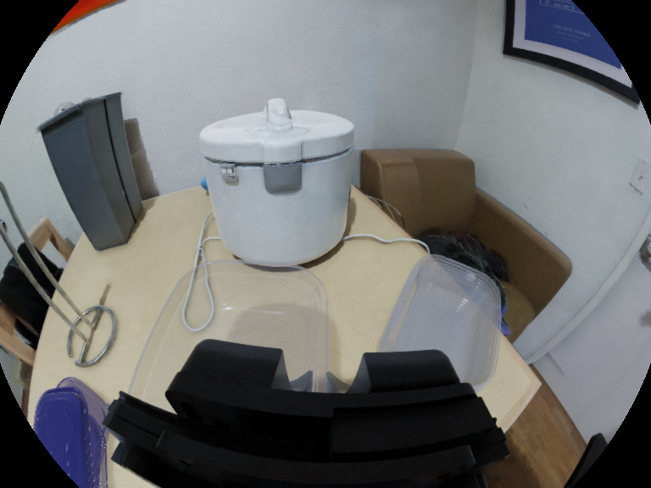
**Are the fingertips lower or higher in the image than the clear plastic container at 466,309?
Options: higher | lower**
lower

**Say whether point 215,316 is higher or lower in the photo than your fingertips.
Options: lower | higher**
higher

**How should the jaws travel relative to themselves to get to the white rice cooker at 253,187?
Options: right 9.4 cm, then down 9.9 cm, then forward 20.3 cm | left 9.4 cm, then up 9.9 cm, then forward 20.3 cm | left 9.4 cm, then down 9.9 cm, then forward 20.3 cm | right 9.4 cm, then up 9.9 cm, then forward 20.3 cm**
left 9.4 cm, then up 9.9 cm, then forward 20.3 cm

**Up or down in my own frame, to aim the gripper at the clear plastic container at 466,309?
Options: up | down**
down

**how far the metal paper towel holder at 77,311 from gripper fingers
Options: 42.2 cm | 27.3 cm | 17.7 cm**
42.2 cm

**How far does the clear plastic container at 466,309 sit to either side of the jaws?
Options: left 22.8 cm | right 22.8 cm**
right 22.8 cm

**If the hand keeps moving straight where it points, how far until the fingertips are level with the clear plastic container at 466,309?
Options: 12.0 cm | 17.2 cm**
17.2 cm

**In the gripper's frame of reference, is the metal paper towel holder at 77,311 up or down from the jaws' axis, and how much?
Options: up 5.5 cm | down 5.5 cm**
down 5.5 cm

